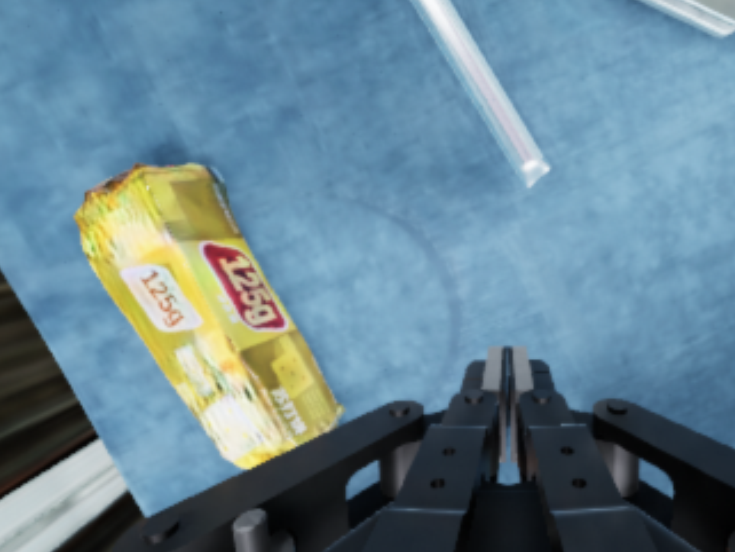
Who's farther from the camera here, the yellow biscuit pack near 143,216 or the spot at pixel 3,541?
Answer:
The spot at pixel 3,541
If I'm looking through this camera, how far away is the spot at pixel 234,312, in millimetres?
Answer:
267 millimetres
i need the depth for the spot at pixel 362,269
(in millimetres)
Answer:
278 millimetres
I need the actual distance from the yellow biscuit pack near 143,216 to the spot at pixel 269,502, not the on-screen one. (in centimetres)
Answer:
20.5 centimetres
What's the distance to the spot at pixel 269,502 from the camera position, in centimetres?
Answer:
8.7 centimetres
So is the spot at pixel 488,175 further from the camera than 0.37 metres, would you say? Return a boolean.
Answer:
False
